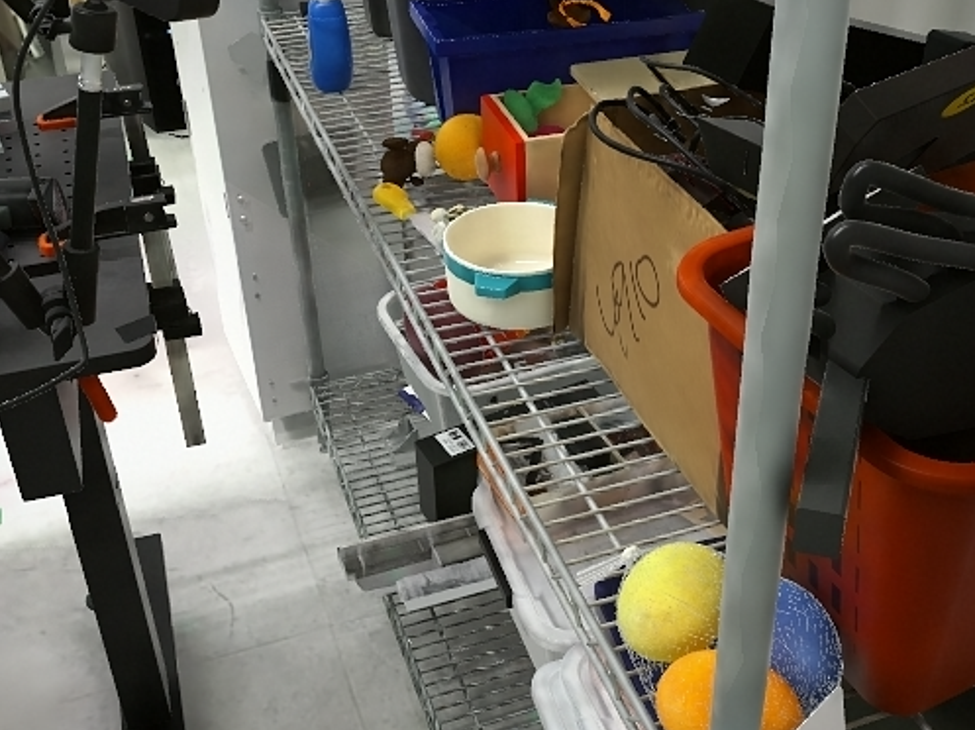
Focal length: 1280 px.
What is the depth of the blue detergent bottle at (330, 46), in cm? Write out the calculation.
True size ~ 10.3 cm
Opposite edges: (330, 0), (330, 92)
Size in pixels = 92 - 0 = 92 px
Distance = focal length * true size / size in pixels = 1280 * 10.3 / 92 = 143.3 cm
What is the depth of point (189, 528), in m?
1.95
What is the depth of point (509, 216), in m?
1.13
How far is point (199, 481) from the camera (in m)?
2.04
